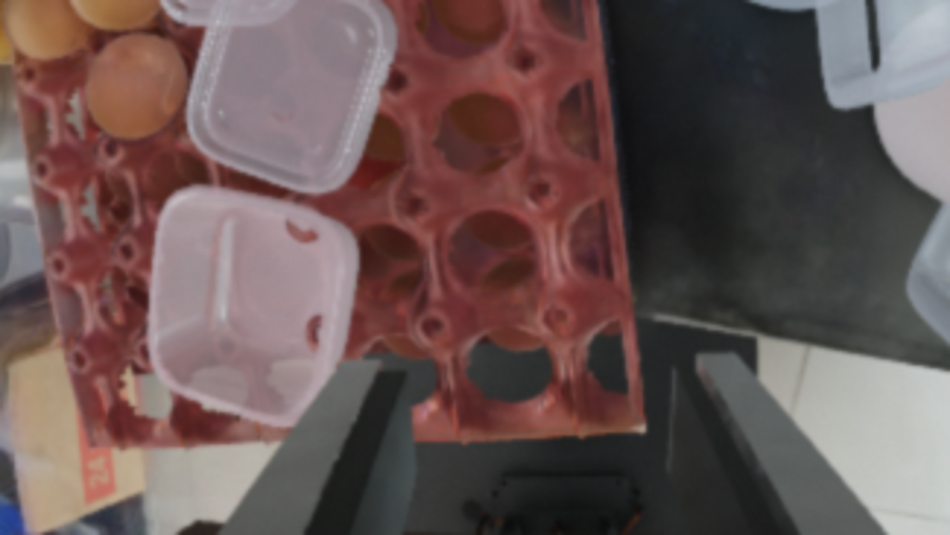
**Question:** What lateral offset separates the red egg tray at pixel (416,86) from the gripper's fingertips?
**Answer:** Left: 4.1 cm

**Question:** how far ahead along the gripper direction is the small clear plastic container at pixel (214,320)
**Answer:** 21.8 cm

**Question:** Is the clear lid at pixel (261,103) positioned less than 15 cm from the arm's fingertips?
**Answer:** No

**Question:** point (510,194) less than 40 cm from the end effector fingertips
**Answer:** Yes

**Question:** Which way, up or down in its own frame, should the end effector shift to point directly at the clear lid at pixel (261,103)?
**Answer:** Up

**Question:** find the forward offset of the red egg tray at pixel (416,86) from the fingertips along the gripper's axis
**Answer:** 21.4 cm

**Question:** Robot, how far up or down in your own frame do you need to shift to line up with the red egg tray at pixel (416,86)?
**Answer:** Up: 3.1 cm

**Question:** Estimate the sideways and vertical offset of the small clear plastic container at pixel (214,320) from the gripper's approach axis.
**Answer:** Left: 13.0 cm, then down: 5.9 cm

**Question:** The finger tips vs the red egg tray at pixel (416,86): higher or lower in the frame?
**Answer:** Lower

